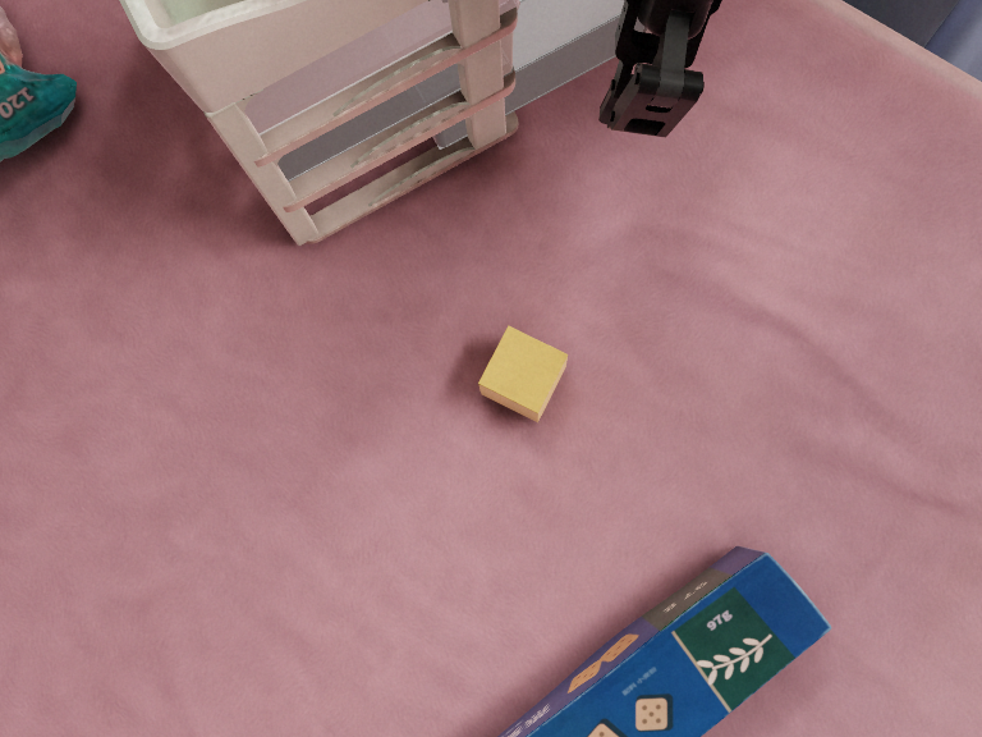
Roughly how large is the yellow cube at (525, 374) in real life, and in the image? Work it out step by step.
Actual span ≈ 4.0 cm
Opposite edges: (491, 357), (554, 389)
Span in the image = √((554 - 491)² + (389 - 357)²) = 71 px
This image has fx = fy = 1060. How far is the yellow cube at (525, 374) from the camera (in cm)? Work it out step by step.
Depth = focal length × actual span / span in the image = 1060 × 4.0 / 71 = 59.7 cm
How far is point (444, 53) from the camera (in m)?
0.496
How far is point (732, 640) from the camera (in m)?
0.503
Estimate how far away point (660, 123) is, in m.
0.462
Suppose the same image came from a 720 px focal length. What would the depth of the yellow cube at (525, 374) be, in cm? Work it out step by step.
Depth = focal length × actual span / span in the image = 720 × 4.0 / 71 = 40.6 cm
